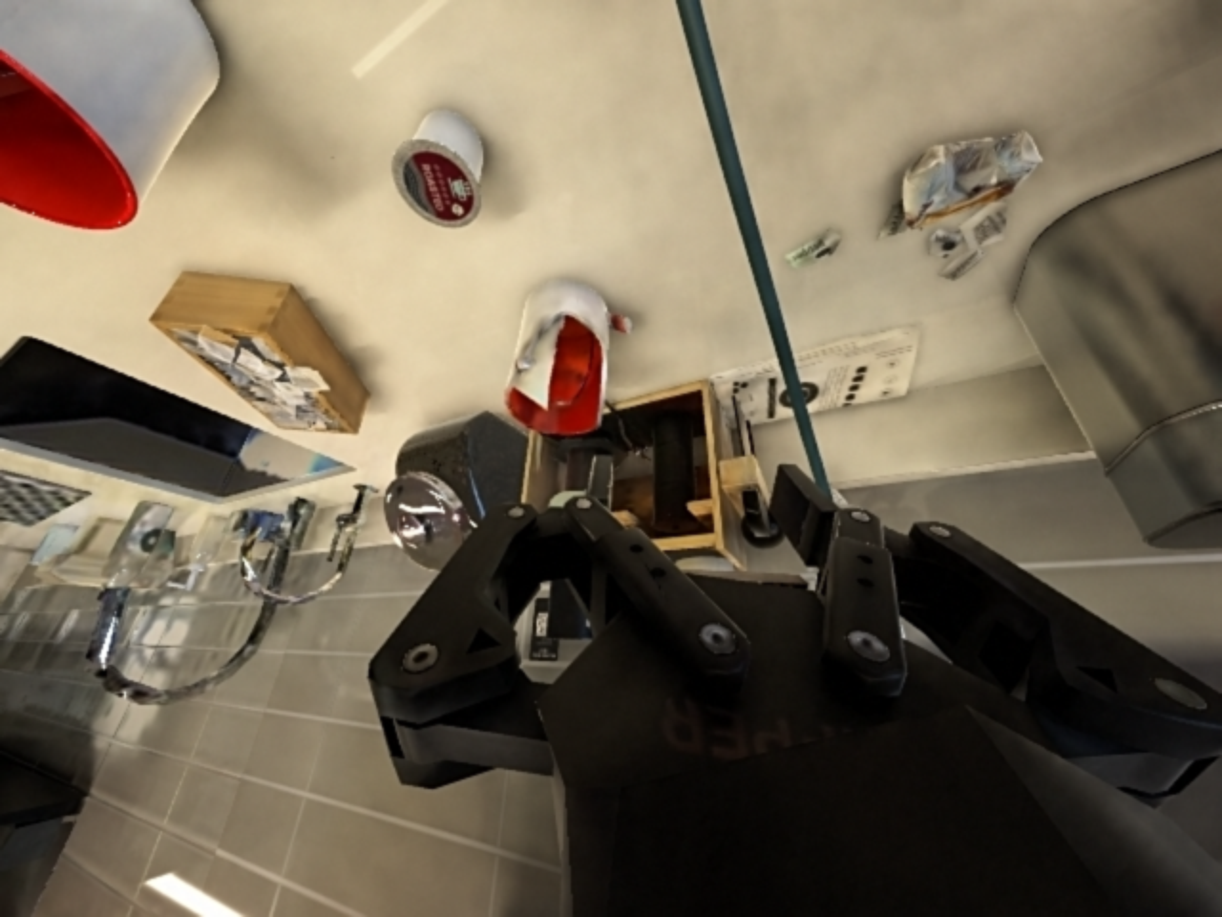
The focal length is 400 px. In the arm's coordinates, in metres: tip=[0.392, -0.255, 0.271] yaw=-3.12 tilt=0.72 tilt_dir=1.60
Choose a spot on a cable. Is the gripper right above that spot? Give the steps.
Cable: pixel (711, 79)
Going straight down, the gripper lands at: (669, 163)
Gap right in the image ≈ 0.005 m
Gap up in the image ≈ 0.073 m
Image right, in the arm's axes = (cos(yaw), sin(yaw)) = (cos(-3.12), sin(-3.12)) = (-1.000, -0.022)
Image up, in the arm's axes = (-sin(yaw), cos(yaw)) = (0.022, -1.000)
Move = gap right × image right + gap up × image up = 0.005 × (-1.000, -0.022) + 0.073 × (0.022, -1.000) = (-0.003, -0.073) m
Target = tip + move = (0.392, -0.255) + (-0.003, -0.073) = (0.389, -0.328) m
Distance to move = √((-0.003)² + (-0.073)²) = 0.073 m
Lined up (within 0.02 m)? 0.073 ≥ 0.02, so no
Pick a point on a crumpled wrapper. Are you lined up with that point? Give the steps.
Crumpled wrapper: pixel (995, 172)
Going straight down, the gripper lands at: (669, 163)
Gap right in the image ≈ 0.190 m
Gap up in the image ≈ 0.016 m, ignoring height (the point only appears below the landing spot because of the viewpoint)
Image right, in the arm's axes = (cos(yaw), sin(yaw)) = (cos(-3.12), sin(-3.12)) = (-1.000, -0.022)
Image up, in the arm's axes = (-sin(yaw), cos(yaw)) = (0.022, -1.000)
Move = gap right × image right + gap up × image up = 0.190 × (-1.000, -0.022) + 0.016 × (0.022, -1.000) = (-0.190, -0.020) m
Target = tip + move = (0.392, -0.255) + (-0.190, -0.020) = (0.202, -0.275) m
Distance to move = √((-0.190)² + (-0.020)²) = 0.191 m
Lined up (within 0.02 m)? 0.191 ≥ 0.02, so no
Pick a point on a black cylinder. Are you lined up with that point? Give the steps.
Black cylinder: pixel (676, 426)
Going straight down, the gripper lands at: (669, 163)
Gap right in the image ≈ 0.048 m
Gap up in the image ≈ -0.282 m
Image right, in the arm's axes = (cos(yaw), sin(yaw)) = (cos(-3.12), sin(-3.12)) = (-1.000, -0.022)
Image up, in the arm's axes = (-sin(yaw), cos(yaw)) = (0.022, -1.000)
Move = gap right × image right + gap up × image up = 0.048 × (-1.000, -0.022) + (-0.282) × (0.022, -1.000) = (-0.054, 0.281) m
Target = tip + move = (0.392, -0.255) + (-0.054, 0.281) = (0.338, 0.026) m
Distance to move = √((-0.054)² + 0.281²) = 0.286 m
Lined up (within 0.02 m)? 0.286 ≥ 0.02, so no
